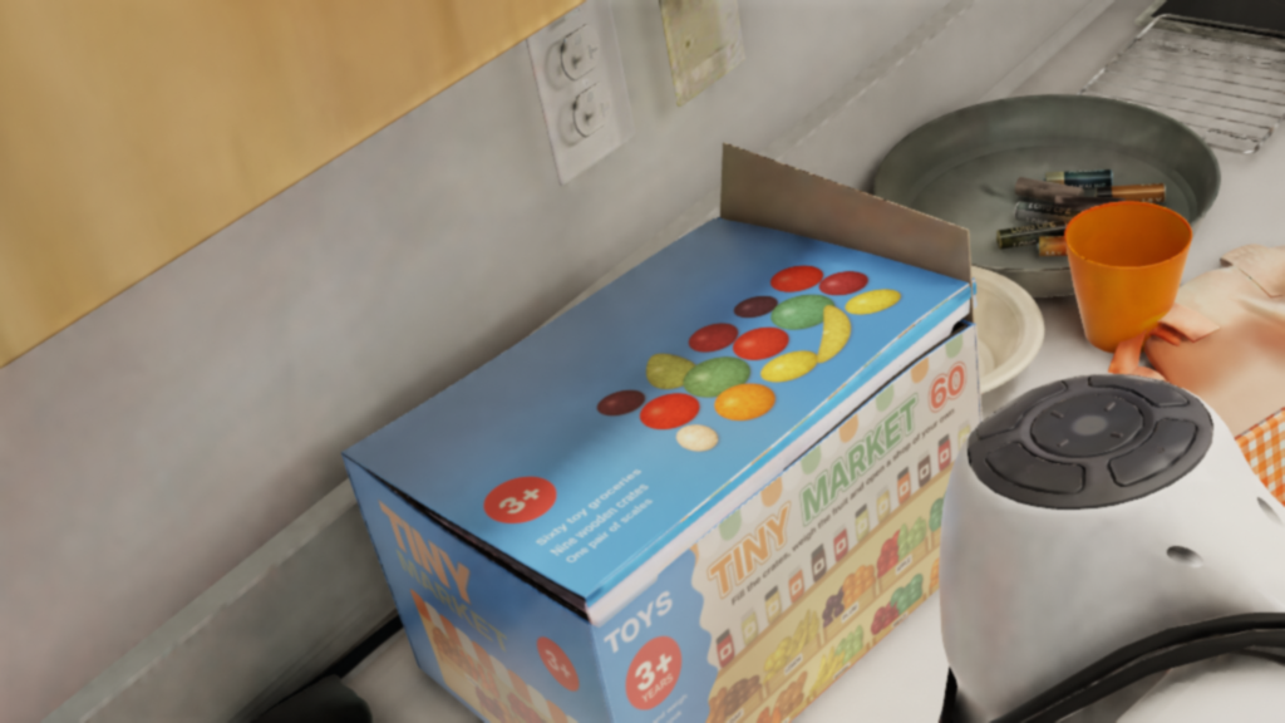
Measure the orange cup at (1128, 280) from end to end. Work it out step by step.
Real span ≈ 9.3 cm
Edge pixels: (1128, 202), (1128, 340)
Span in pixels = 340 - 202 = 138 px
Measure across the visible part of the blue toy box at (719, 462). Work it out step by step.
Real span ≈ 36.7 cm
Edge pixels: (443, 686), (971, 259)
Span in pixels = √((971 - 443)² + (686 - 259)²) = 679 px
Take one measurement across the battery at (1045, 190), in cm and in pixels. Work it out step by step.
Real span ≈ 4.4 cm
Edge pixels: (1015, 185), (1070, 195)
Span in pixels = √((1070 - 1015)² + (195 - 185)²) = 56 px
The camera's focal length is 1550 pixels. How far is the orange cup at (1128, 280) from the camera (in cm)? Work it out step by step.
Depth = focal length · real span / span in pixels = 1550 · 9.3 / 138 = 104.5 cm
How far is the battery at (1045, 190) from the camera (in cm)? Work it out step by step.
Depth = focal length · real span / span in pixels = 1550 · 4.4 / 56 = 121.8 cm
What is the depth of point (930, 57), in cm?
122.4
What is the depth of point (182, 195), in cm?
32.3
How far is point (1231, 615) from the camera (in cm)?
41.3
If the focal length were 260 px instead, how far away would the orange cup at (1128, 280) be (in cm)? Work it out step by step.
Depth = focal length · real span / span in pixels = 260 · 9.3 / 138 = 17.5 cm
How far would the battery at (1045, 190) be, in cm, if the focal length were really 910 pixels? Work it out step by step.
Depth = focal length · real span / span in pixels = 910 · 4.4 / 56 = 71.5 cm
